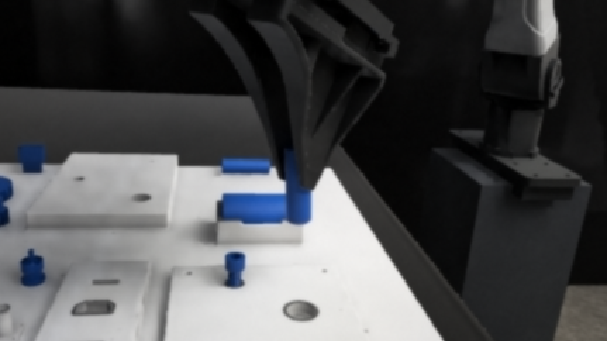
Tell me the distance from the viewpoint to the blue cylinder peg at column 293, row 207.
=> 12.8 in
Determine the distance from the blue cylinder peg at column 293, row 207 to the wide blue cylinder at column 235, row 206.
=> 3.6 in
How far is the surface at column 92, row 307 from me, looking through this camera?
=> 12.2 in
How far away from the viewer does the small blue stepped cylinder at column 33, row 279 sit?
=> 13.2 in
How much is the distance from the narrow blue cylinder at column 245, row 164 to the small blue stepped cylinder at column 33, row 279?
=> 10.0 in
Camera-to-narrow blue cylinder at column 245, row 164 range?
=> 21.7 in
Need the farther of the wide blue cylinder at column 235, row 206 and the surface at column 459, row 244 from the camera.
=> the surface at column 459, row 244
